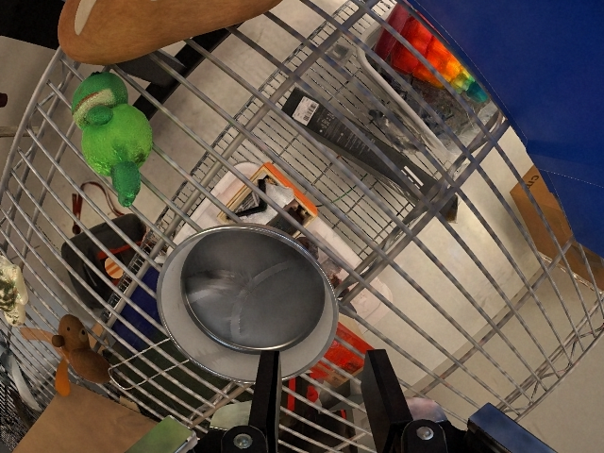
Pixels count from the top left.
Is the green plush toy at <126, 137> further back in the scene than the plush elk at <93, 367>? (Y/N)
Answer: N
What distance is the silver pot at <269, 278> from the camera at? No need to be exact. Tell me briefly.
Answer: The depth of the silver pot at <269, 278> is 0.17 metres.
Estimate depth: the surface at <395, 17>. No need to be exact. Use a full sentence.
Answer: The camera sees the surface at <395, 17> at a depth of 0.41 metres.
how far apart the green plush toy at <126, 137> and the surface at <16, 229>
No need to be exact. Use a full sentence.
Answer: The segment joining the green plush toy at <126, 137> and the surface at <16, 229> has a length of 0.16 metres.
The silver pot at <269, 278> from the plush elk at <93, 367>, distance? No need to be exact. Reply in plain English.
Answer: Straight-line distance, the silver pot at <269, 278> to the plush elk at <93, 367>: 0.16 metres.
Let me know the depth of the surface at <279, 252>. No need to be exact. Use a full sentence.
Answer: The distance between the camera and the surface at <279, 252> comes out to 0.17 metres.
